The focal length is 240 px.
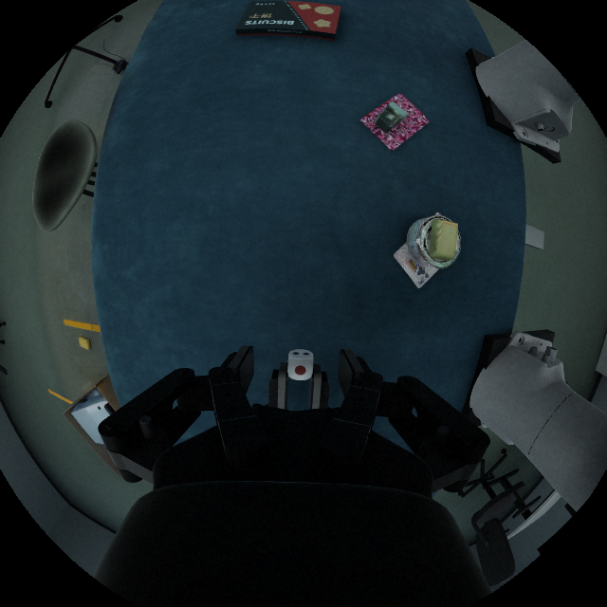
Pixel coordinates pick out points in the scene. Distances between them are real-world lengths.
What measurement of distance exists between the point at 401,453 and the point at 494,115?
432mm

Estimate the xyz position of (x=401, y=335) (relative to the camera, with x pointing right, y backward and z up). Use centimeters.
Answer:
(12.7, -28.8, -4.1)

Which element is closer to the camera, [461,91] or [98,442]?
[461,91]

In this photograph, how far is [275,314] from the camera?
28.1cm

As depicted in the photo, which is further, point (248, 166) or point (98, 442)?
point (98, 442)

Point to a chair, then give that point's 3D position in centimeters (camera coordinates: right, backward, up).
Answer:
(58, 203), at (-87.8, -46.9, 35.8)

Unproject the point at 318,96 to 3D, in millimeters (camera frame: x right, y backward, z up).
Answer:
(18, -218, 259)

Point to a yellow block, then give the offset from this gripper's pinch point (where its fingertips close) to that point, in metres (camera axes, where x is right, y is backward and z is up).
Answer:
[446, 229], offset (0.150, -0.053, 0.115)

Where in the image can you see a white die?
(299, 365)

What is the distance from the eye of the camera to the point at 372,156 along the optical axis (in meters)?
0.24

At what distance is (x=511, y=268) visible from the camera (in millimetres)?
266

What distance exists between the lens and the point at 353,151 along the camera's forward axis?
0.24 metres

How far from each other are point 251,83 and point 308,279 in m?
0.28

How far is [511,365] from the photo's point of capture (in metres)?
0.24

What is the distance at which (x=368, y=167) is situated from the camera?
241mm

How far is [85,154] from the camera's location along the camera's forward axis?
43.7 centimetres

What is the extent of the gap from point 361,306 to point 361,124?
0.23 metres

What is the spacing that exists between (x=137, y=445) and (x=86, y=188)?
1.61 metres

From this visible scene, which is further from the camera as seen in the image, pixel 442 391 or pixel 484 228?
pixel 442 391

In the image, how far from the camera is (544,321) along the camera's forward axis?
3.455ft

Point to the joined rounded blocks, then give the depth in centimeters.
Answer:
[388, 114], 20.3 centimeters
